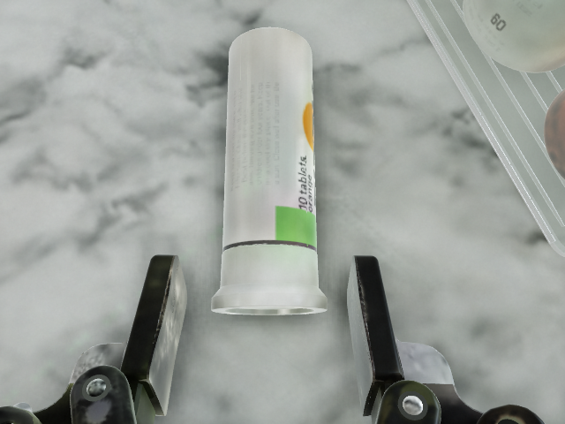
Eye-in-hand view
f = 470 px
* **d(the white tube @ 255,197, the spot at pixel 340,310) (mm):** 52
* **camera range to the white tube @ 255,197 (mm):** 133
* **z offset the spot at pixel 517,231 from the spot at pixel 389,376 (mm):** 66
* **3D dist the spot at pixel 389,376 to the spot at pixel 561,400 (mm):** 91
